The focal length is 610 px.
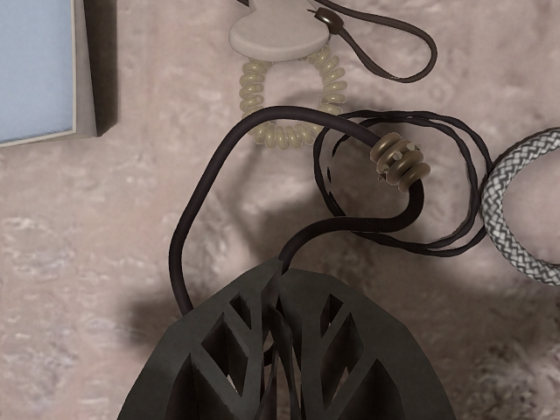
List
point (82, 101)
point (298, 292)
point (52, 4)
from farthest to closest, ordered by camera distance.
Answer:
point (52, 4) → point (82, 101) → point (298, 292)

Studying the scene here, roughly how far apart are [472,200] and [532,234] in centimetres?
2.7

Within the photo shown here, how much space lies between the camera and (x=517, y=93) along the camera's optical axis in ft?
0.724

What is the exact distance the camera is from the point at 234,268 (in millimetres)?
219

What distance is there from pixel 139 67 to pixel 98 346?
102mm

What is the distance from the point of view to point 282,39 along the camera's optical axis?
0.198m

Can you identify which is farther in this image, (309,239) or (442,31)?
(442,31)

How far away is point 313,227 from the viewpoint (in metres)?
0.140

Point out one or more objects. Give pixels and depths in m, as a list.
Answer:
- grey braided hair tie [511, 162]: 0.210 m
- black hair tie [399, 153]: 0.131 m

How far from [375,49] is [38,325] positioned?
157mm

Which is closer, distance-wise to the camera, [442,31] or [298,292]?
[298,292]

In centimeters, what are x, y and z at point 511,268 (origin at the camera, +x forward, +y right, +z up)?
(22.0, 8.3, -2.1)

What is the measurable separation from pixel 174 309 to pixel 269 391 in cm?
12.6

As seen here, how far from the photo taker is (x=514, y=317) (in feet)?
0.721

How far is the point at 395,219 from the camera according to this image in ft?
0.434

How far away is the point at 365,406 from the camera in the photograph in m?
0.110

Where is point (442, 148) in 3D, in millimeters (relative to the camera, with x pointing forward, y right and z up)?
(220, 58, 22)

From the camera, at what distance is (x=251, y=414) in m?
0.097
